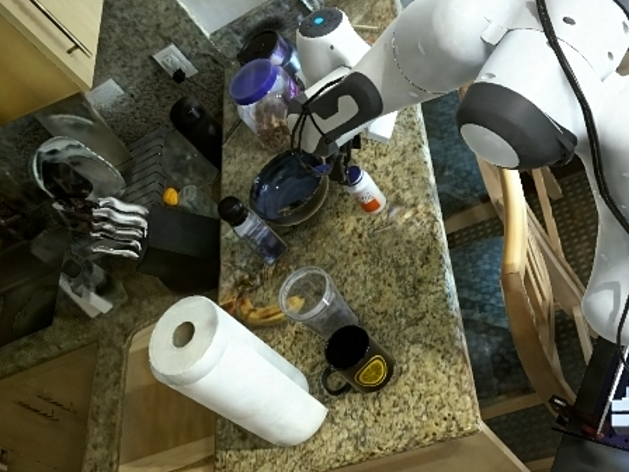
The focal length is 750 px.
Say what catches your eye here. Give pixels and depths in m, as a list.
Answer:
- black mug (362, 367): 1.201 m
- white paper towel roll (239, 378): 1.129 m

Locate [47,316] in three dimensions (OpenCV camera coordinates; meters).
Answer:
(-0.865, 0.260, 2.359)

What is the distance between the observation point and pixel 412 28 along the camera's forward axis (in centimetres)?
82.6

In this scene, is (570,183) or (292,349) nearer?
(292,349)

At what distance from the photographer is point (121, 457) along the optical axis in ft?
5.22

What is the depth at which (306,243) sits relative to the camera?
154.0 cm

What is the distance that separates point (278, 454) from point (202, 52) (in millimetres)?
1156

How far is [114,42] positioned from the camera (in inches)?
77.69

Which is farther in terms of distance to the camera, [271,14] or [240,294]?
[271,14]

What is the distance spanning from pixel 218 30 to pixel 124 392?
958 millimetres

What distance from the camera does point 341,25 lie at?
1.10 meters

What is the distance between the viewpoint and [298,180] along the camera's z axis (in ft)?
5.40

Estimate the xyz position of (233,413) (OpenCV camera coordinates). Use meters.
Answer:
(-0.131, 0.287, 1.182)

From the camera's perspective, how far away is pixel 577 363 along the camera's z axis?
2137 mm

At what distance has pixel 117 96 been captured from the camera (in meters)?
2.11

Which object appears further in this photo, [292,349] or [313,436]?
[292,349]

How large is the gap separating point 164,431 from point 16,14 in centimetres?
86.6

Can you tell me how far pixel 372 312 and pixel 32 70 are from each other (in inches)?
29.62
